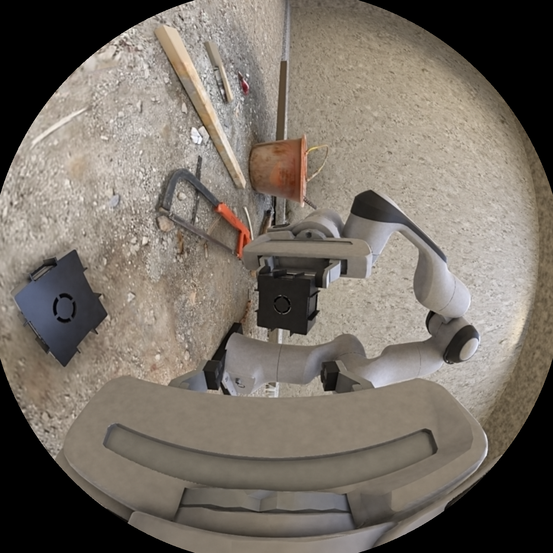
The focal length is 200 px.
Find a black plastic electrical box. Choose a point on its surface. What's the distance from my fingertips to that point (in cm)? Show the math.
Where the fingertips would meet: at (271, 369), depth ~ 14.1 cm
Black plastic electrical box: at (306, 300), depth ~ 21.3 cm
Forward = object depth - fingertip depth = 21.3 - 14.1 = 7.2 cm
Right of the fingertips ~ 3.7 cm
Down from the fingertips ~ -4.4 cm
Distance = sqrt(forward**2 + right**2 + down**2) = sqrt(7.2**2 + 3.7**2 + (-4.4)**2) = 9.2 cm
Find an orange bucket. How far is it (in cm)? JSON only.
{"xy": [276, 168], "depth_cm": 58.2}
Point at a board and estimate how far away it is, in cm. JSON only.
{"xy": [214, 61], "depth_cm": 23.9}
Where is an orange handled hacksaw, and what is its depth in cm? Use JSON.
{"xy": [240, 227], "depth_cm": 55.4}
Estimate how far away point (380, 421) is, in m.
0.064
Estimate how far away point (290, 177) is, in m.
0.585
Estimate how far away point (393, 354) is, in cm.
42.5
